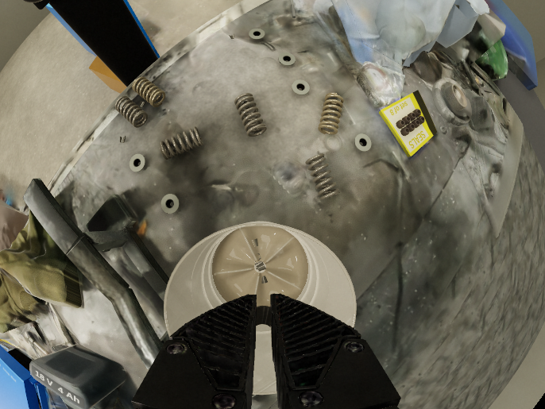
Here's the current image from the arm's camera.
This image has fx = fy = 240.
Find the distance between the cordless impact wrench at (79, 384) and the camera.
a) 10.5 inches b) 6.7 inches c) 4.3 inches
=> b) 6.7 inches
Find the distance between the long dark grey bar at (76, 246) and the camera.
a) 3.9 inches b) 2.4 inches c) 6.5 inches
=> c) 6.5 inches
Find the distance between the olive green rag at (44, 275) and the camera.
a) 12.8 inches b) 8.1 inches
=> b) 8.1 inches
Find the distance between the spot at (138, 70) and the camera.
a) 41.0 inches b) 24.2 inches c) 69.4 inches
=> b) 24.2 inches
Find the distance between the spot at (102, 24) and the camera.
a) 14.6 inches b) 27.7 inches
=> a) 14.6 inches
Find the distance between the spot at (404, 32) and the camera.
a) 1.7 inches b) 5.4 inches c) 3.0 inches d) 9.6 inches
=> d) 9.6 inches
